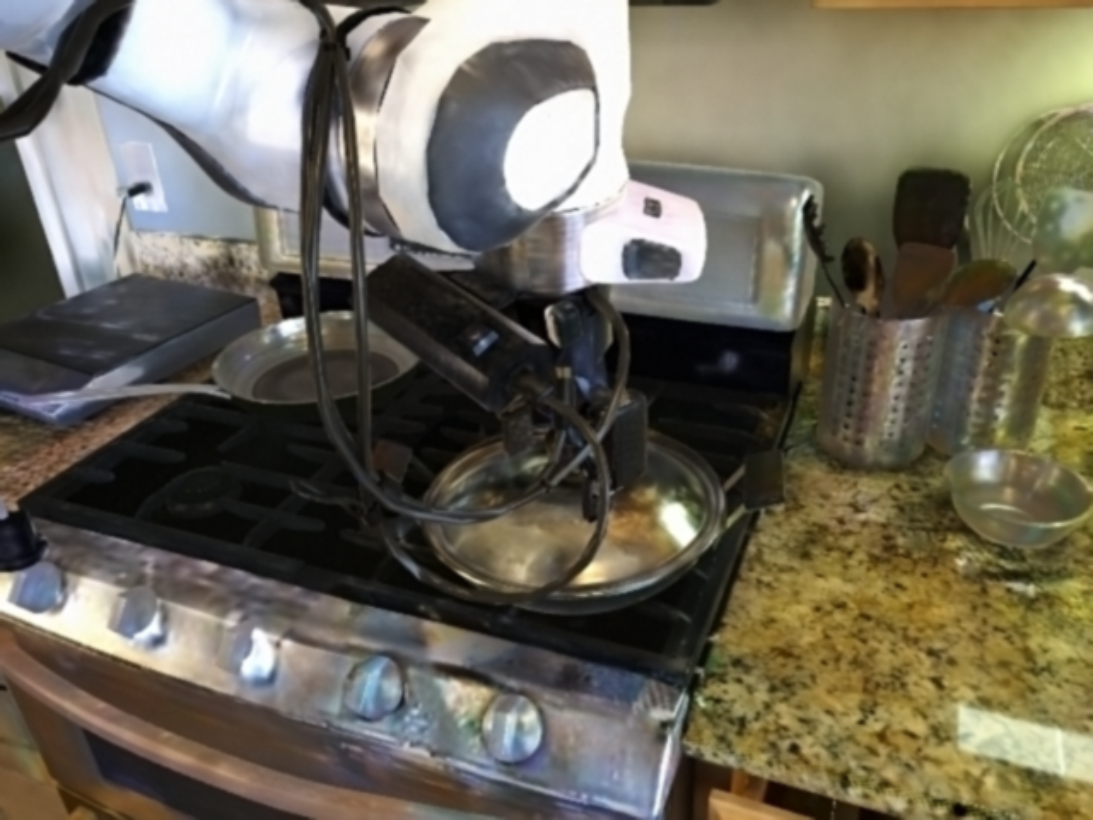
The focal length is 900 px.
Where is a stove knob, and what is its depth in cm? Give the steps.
Pixel: (516, 725)
Opposite edges: (502, 697), (523, 760)
Span in pixels = sqrt((523 - 502)^2 + (760 - 697)^2) = 66 px
True span ≈ 5.0 cm
Distance = focal length * true span / span in pixels = 900 * 5.0 / 66 = 68.2 cm
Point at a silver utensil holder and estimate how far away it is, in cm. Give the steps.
Pixel: (890, 380)
Opposite edges: (825, 363), (935, 383)
Span in pixels = sqrt((935 - 825)^2 + (383 - 363)^2) = 112 px
True span ≈ 11.6 cm
Distance = focal length * true span / span in pixels = 900 * 11.6 / 112 = 93.2 cm
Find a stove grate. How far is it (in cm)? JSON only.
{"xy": [134, 439], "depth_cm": 109.8}
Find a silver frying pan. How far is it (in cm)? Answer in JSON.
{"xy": [251, 371], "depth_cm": 119.7}
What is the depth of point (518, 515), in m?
0.736
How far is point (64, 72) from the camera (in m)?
0.268
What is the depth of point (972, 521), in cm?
87.1
